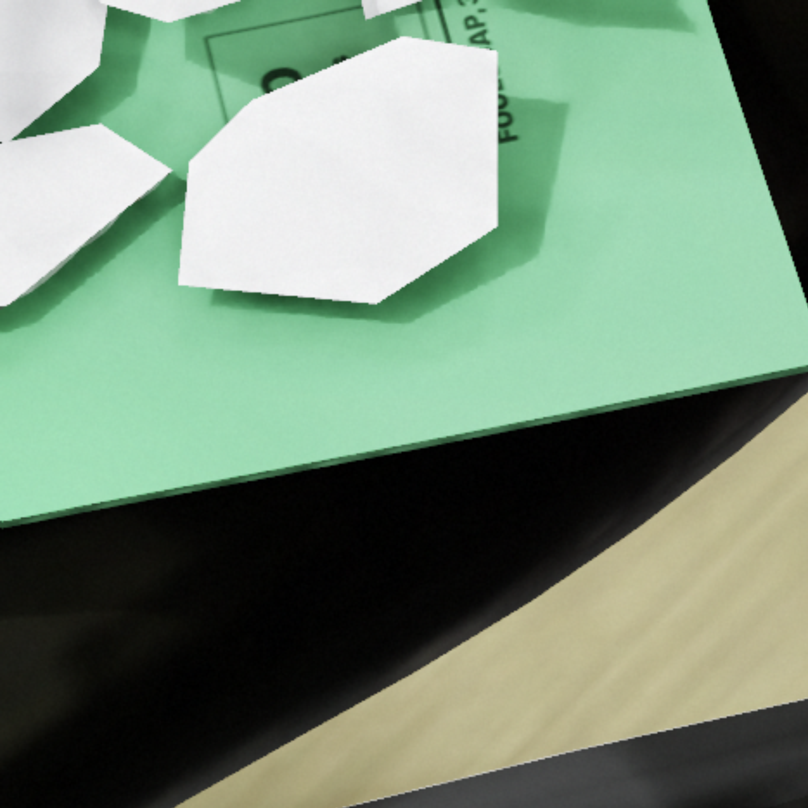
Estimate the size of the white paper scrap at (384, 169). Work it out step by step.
Real span ≈ 4.4 cm
Edges: (199, 153), (496, 179)
Span in pixels = √((496 − 199)² + (179 − 153)²) = 298 px
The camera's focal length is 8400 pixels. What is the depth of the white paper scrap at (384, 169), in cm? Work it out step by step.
Depth = focal length × real span ÷ span in pixels = 8400 × 4.4 ÷ 298 = 124.0 cm
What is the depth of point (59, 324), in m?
1.22
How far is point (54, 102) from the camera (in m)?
1.24
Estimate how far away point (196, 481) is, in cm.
119.6
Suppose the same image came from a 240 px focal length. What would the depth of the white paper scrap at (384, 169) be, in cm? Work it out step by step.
Depth = focal length × real span ÷ span in pixels = 240 × 4.4 ÷ 298 = 3.5 cm
